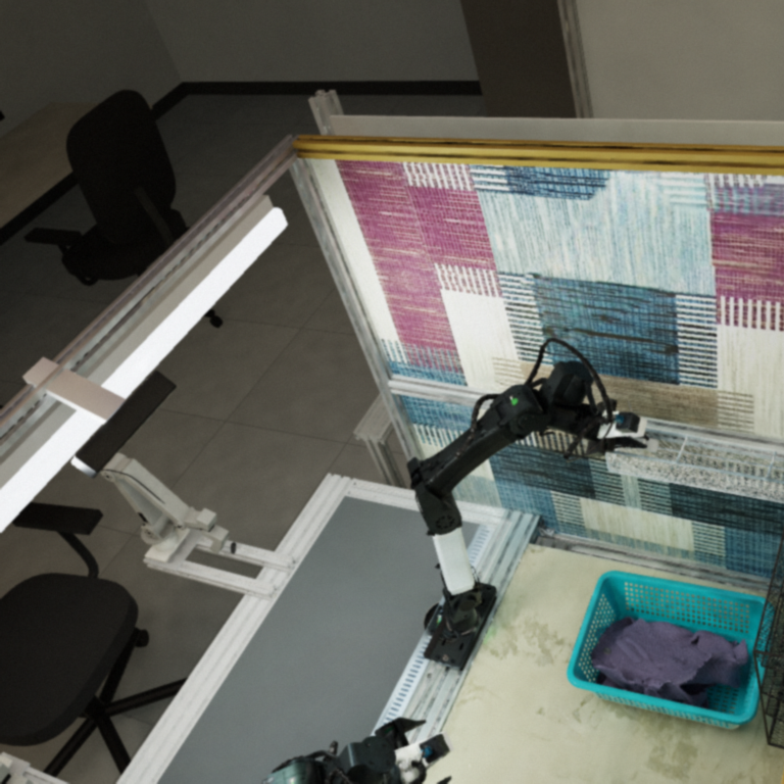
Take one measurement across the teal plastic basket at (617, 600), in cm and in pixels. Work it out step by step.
True size ≈ 24.9 cm
Opposite edges: (657, 711), (687, 583)
Size in pixels = √((687 − 657)² + (711 − 583)²) = 131 px
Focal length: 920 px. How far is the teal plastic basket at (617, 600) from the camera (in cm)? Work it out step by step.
Depth = focal length × true size ÷ size in pixels = 920 × 24.9 ÷ 131 = 174.9 cm
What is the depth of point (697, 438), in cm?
171.0
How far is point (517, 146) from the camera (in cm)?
142.4
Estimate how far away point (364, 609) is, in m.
2.051
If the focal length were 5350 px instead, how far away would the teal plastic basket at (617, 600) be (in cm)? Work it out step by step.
Depth = focal length × true size ÷ size in pixels = 5350 × 24.9 ÷ 131 = 1016.9 cm
